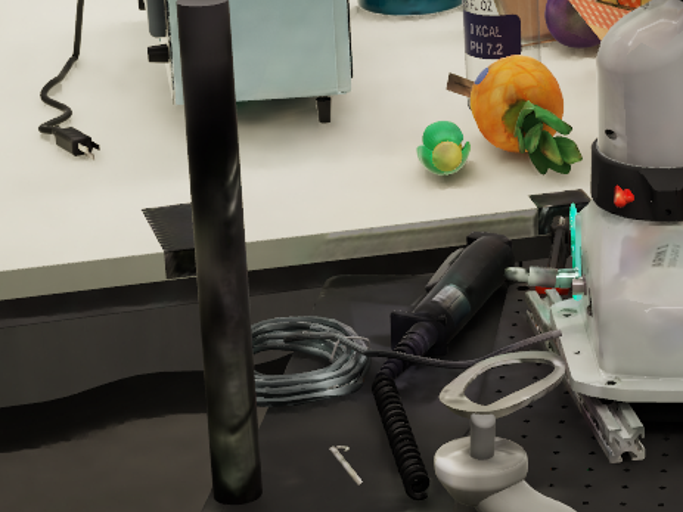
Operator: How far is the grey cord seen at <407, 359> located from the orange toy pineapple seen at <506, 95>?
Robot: 0.43m.
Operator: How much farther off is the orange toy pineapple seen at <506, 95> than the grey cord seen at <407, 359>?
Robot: 0.35m.
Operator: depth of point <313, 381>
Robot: 1.86m.
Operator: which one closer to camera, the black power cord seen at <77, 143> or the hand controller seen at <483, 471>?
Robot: The hand controller.
